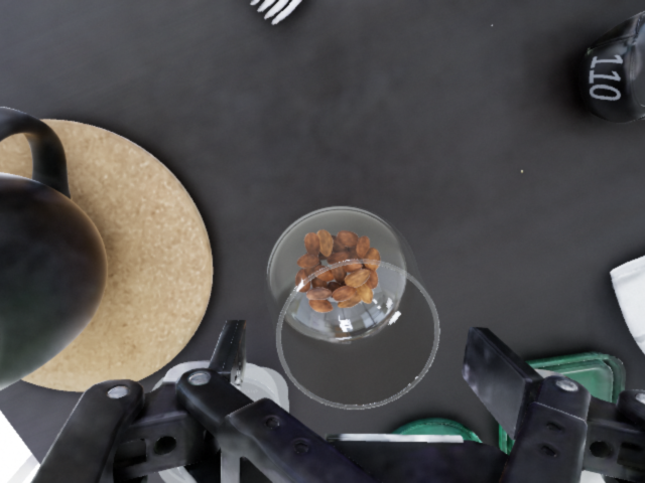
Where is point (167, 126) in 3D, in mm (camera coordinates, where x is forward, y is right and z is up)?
(249, -97, 72)

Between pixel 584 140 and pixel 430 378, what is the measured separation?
7.59 inches

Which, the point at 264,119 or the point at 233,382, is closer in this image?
the point at 233,382

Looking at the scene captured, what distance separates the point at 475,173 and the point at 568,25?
3.99 inches

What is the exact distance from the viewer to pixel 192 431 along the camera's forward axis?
0.331 feet

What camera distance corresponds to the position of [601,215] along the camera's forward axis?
28.0 cm

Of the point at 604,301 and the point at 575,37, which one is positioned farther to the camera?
the point at 604,301

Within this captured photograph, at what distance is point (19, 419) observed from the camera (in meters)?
0.29

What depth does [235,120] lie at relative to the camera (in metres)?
0.25

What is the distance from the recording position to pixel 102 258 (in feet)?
0.72

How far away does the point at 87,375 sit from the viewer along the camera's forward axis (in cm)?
27.4

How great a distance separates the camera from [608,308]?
0.30 m

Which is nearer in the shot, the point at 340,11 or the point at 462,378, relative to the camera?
the point at 340,11

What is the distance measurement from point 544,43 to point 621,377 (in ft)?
0.79

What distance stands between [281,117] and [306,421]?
220 mm

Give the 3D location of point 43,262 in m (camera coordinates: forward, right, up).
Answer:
(0.174, -0.122, -0.009)

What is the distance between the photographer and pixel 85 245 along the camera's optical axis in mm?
203
